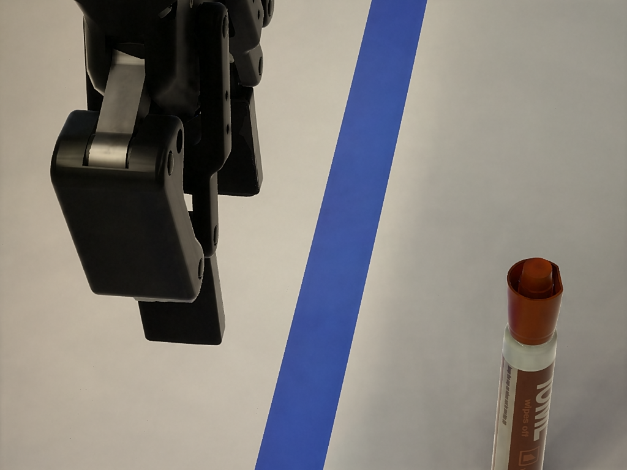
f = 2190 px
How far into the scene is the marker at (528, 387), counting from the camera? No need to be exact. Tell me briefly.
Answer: Somewhere near 71 centimeters.
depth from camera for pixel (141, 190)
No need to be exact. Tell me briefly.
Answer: Approximately 51 centimeters.
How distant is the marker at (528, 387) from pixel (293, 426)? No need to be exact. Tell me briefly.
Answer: Straight line: 12 centimeters.
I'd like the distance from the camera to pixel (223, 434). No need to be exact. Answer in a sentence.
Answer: That's 79 centimeters.
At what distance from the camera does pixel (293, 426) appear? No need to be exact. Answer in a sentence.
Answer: That's 79 centimeters.
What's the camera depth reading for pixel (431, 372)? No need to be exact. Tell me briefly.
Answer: 81 centimeters or so.
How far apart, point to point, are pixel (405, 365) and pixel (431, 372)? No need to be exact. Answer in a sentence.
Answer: I'd say 1 centimeter.
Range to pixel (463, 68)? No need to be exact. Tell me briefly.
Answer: Estimated at 93 centimeters.
